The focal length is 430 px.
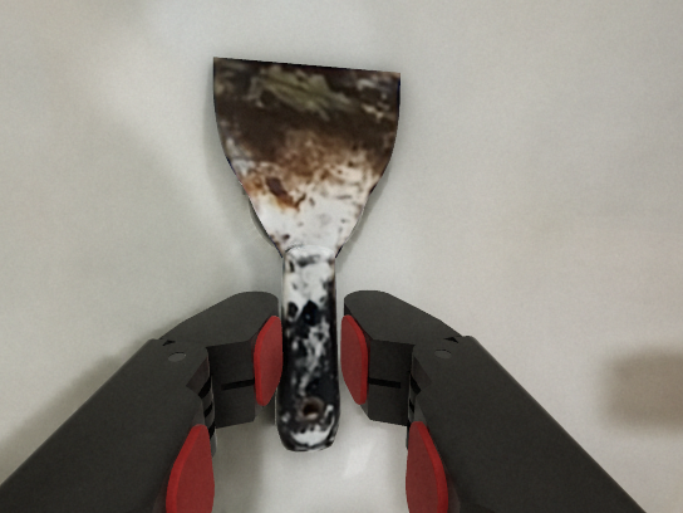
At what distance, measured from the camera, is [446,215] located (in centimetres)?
24.4

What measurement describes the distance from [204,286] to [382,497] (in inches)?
5.63

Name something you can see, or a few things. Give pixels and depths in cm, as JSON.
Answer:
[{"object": "putty knife", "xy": [276, 126], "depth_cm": 21.5}]

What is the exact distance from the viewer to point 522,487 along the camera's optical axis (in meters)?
0.100

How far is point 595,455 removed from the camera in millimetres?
186

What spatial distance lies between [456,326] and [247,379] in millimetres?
123

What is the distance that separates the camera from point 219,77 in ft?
0.682

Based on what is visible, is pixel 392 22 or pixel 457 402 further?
pixel 392 22

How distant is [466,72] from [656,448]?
188 mm

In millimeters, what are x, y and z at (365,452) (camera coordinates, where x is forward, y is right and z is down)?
(230, 12, 105)

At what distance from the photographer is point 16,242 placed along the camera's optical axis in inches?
6.34

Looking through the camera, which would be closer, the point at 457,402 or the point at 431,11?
the point at 457,402

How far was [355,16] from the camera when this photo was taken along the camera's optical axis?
224 millimetres

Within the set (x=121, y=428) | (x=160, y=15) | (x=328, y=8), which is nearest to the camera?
(x=121, y=428)

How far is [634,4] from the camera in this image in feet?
0.605

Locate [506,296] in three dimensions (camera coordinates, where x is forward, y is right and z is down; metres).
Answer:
(0.230, 0.085, 0.021)

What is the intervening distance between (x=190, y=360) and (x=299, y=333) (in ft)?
0.243

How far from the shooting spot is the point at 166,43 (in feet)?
0.645
